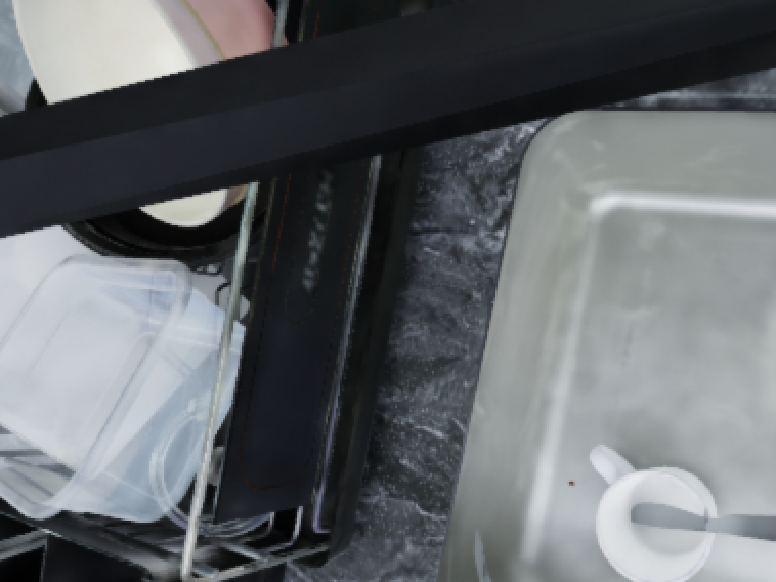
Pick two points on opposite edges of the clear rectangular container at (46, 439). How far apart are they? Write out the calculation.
Actual span ≈ 13.4 cm
Edge pixels: (28, 516), (190, 268)
Span in pixels = √((190 - 28)² + (516 - 268)²) = 296 px
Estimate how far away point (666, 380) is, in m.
0.535
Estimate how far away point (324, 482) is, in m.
0.419
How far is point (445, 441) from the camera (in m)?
0.455
